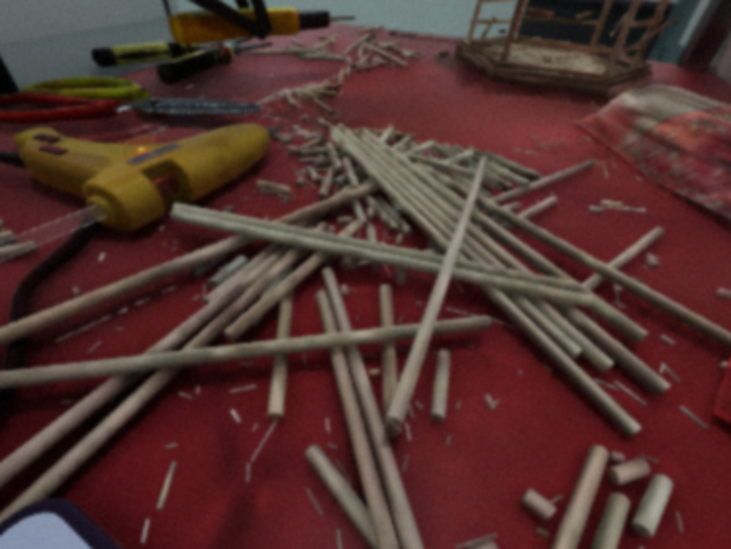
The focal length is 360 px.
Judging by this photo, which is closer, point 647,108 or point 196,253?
point 196,253

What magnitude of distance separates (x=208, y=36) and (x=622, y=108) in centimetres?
34.8

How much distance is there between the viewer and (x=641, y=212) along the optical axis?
0.718ft

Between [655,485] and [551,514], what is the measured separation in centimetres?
3.3

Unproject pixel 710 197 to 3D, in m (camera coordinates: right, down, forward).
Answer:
(0.207, -0.045, 0.221)

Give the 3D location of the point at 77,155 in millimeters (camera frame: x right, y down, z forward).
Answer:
(-147, -59, 187)

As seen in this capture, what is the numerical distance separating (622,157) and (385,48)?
0.376 m

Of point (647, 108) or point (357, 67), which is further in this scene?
point (357, 67)

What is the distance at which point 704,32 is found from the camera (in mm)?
512

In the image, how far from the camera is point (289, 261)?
0.502 ft

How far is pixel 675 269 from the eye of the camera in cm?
17.8

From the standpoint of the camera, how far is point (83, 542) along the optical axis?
0.230ft

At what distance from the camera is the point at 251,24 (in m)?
0.332

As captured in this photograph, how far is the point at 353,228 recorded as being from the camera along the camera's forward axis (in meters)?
0.174

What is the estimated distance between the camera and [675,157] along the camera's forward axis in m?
0.247

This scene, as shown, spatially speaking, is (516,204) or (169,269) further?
(516,204)

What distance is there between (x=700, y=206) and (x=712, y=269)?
7.3 cm
